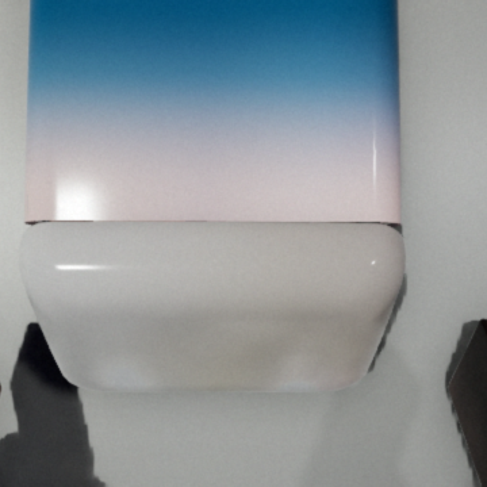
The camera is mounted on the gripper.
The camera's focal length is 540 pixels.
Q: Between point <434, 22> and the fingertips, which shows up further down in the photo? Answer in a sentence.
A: The fingertips are further down in the photo.
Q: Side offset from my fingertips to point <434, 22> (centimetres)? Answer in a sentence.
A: The horizontal offset in the image from the tool tip to point <434, 22> is 4.6 cm right.
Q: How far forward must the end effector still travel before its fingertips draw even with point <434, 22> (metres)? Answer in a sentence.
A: Measured along the approach axis, the fingertips are short of point <434, 22> by 0.051 m.
